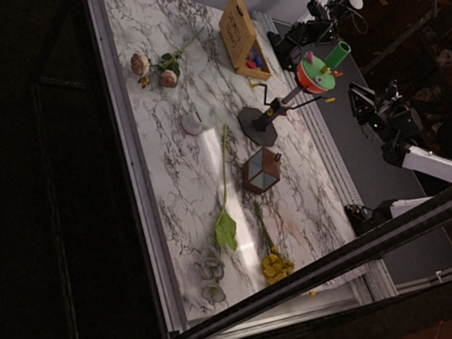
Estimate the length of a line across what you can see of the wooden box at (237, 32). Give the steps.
Real span ≈ 26.8 cm
Endpoints: (227, 3), (254, 78)
Span in the image = √((254 − 227)² + (78 − 3)²) = 80 px
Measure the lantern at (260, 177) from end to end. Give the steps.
Real span ≈ 13.9 cm
Endpoints: (259, 194), (264, 147)
Span in the image = √((264 − 259)² + (194 − 147)²) = 47 px
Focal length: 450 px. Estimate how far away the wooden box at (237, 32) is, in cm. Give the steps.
Distance from the camera = focal length × real span ÷ span in the image = 450 × 26.8 ÷ 80 = 150.8 cm
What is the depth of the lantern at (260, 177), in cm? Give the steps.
Distance from the camera = focal length × real span ÷ span in the image = 450 × 13.9 ÷ 47 = 133.1 cm
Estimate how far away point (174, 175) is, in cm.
117.6
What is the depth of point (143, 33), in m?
1.402
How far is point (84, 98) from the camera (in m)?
2.139
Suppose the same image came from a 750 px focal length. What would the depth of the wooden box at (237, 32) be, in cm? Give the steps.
Distance from the camera = focal length × real span ÷ span in the image = 750 × 26.8 ÷ 80 = 251.2 cm
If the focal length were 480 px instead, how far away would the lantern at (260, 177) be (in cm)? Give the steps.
Distance from the camera = focal length × real span ÷ span in the image = 480 × 13.9 ÷ 47 = 142.0 cm
